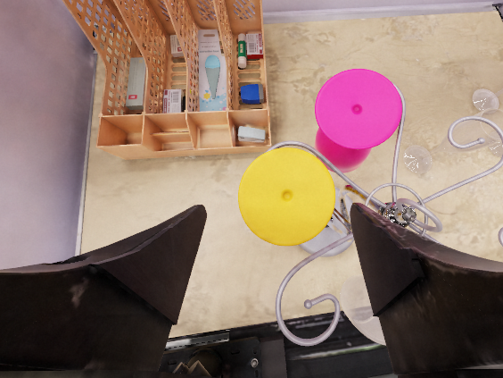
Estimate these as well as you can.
From the lens, the silver wine glass rack at column 327, row 242 is about 19.2in away.
A gripper closing on the yellow wine glass at column 275, row 192 needs an opening of about 3.0in.
The distance from the camera to the yellow wine glass at column 275, row 192 comes out to 7.4in.
